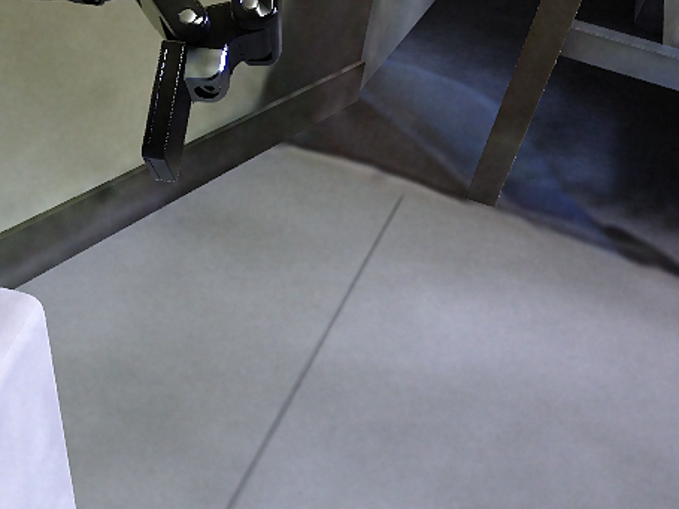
### Which one is more in the foreground, the spot at pixel x=188, y=178 or the spot at pixel x=106, y=118?
the spot at pixel x=106, y=118

### What distance separates the spot at pixel x=548, y=8 from the camera?
67.2 cm

### How much distance lies between the spot at pixel x=102, y=188 and the spot at pixel x=106, y=118, point to point?
6.6 cm

### what is distance between the spot at pixel x=0, y=399 and the spot at pixel x=23, y=266
46.7 cm

### Work out how far the spot at pixel x=2, y=454 is from the spot at pixel x=548, y=8.
65.6 cm

### Tell which is farther away: the spot at pixel x=2, y=454 or the spot at pixel x=102, y=188.
the spot at pixel x=102, y=188

### Distance of the spot at pixel x=0, y=399 from camera < 20 cm?
yep

### the camera and the spot at pixel x=23, y=266 more than 110 cm apart?
nope

